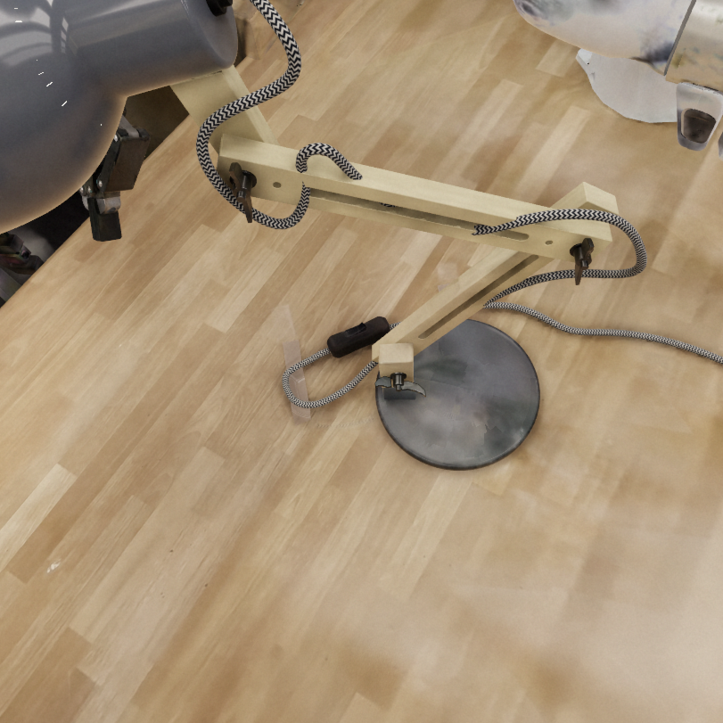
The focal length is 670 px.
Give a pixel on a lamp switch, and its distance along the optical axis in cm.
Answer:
[376, 324], 63.8 cm

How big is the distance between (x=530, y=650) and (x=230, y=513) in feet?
0.88

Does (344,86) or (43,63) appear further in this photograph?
(344,86)

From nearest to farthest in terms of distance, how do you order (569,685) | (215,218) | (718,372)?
(569,685) < (718,372) < (215,218)

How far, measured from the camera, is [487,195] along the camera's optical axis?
375 mm

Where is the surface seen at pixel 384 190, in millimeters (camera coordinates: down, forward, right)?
(-92, 353, 12)

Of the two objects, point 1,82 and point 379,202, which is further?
point 379,202

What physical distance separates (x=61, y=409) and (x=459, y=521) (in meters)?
0.39

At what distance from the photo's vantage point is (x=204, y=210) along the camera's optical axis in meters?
0.74

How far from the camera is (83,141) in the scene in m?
0.30

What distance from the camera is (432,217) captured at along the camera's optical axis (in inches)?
14.90

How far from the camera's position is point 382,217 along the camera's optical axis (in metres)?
0.37

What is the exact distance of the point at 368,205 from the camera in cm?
36.8

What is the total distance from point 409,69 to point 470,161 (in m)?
0.17

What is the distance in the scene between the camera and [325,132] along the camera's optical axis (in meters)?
0.78

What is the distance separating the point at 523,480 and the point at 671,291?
0.805 ft

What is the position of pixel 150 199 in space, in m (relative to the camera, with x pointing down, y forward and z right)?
(-0.185, 0.758, -0.240)

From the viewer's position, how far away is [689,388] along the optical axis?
23.64 inches
